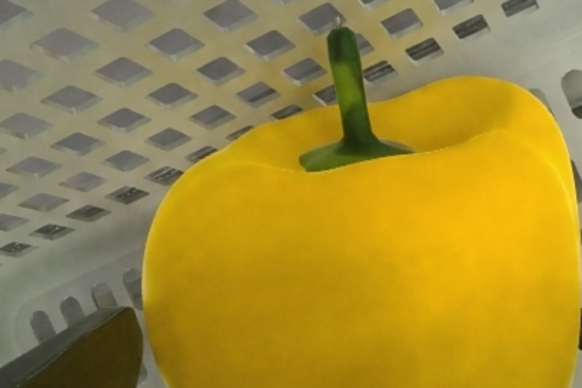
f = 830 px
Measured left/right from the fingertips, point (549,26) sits 3.5 centimeters to the right.
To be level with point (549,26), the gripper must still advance 6.0 centimeters.
